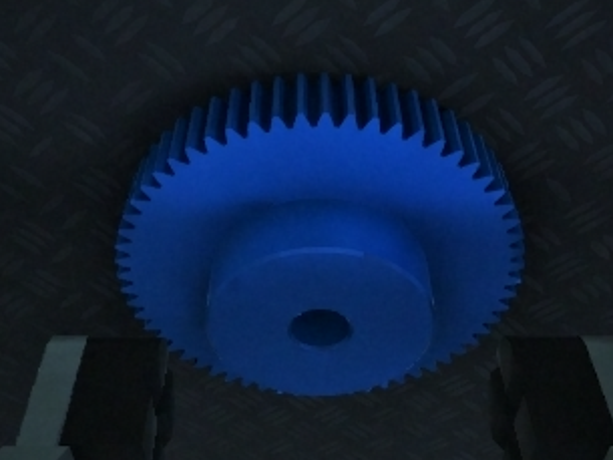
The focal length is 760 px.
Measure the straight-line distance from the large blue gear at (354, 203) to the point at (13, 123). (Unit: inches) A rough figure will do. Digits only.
2
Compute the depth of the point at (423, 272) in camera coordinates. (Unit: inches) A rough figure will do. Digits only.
4
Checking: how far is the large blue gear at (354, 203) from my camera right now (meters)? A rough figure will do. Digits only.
0.11
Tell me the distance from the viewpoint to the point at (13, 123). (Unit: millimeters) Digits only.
110
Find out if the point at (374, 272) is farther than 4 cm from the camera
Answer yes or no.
yes
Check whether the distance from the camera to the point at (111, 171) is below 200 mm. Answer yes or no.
yes
